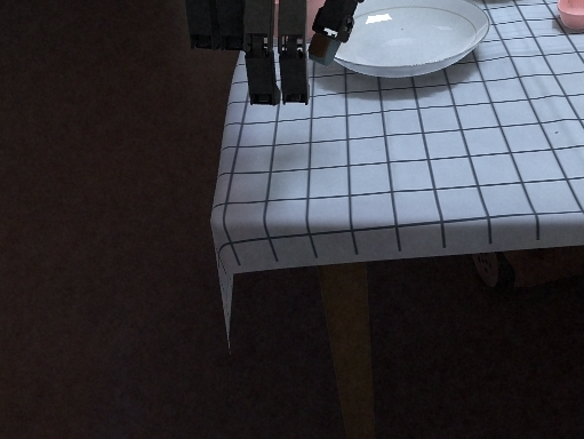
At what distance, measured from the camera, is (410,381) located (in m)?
1.25

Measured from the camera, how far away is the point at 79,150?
2.08 metres

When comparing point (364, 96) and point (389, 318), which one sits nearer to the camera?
point (364, 96)

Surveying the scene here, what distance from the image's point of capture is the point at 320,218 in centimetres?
54.8

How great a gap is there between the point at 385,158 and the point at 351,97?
12.3 cm

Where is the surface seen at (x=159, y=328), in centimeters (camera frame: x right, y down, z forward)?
(-30.0, 24.7, 144.5)

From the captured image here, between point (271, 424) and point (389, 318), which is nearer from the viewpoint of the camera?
point (271, 424)

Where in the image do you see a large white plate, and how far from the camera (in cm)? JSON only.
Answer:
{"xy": [437, 40], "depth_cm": 76.6}

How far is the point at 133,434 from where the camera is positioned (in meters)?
1.24

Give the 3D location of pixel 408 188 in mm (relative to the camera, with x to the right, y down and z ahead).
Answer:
(104, -28, 568)

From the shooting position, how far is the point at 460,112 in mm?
654

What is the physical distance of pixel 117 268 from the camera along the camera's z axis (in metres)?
1.62

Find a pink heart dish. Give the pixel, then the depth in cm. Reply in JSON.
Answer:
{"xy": [574, 7], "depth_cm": 79.0}

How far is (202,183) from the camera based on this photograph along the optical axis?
1853 millimetres

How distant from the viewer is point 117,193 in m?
1.87

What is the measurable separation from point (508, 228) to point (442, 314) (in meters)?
0.89

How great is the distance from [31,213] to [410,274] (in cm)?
110.3

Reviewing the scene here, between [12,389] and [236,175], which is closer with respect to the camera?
[236,175]

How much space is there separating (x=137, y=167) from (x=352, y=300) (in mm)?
1389
